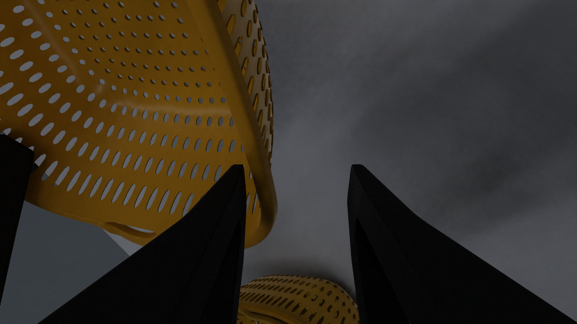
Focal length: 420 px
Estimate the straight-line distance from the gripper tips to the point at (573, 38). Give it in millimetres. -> About 156 mm straight-line.
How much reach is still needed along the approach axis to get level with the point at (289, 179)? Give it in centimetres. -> Estimated 18.7 cm.
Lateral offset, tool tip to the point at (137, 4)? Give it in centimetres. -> It's 5.8 cm left.
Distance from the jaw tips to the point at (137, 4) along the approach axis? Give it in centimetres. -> The point at (137, 4): 6.9 cm.
